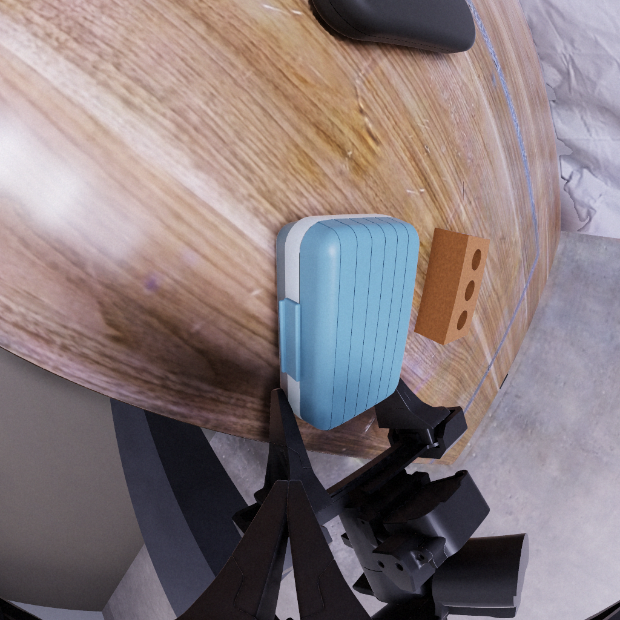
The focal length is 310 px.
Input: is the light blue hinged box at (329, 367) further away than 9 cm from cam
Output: yes
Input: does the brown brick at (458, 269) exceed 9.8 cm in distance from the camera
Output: yes
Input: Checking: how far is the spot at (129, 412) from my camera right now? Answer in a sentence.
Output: The camera is 57.3 cm from the spot at (129, 412).
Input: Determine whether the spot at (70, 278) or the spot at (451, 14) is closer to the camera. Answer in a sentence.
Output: That's the spot at (70, 278).
